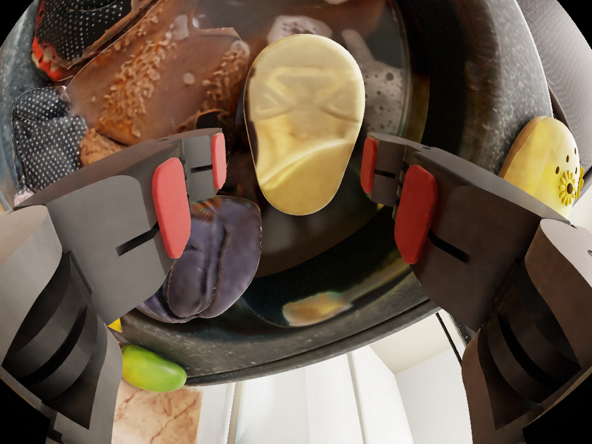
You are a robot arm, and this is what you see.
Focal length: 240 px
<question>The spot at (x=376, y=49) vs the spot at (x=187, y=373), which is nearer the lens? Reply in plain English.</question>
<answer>The spot at (x=376, y=49) is in front.</answer>
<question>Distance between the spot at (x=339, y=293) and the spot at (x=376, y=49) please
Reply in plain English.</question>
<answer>I get 8.8 in.</answer>
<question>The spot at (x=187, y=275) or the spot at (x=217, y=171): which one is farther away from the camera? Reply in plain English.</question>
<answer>Farther: the spot at (x=187, y=275)</answer>
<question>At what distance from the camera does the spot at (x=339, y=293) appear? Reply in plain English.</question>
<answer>That's 8.1 in.</answer>
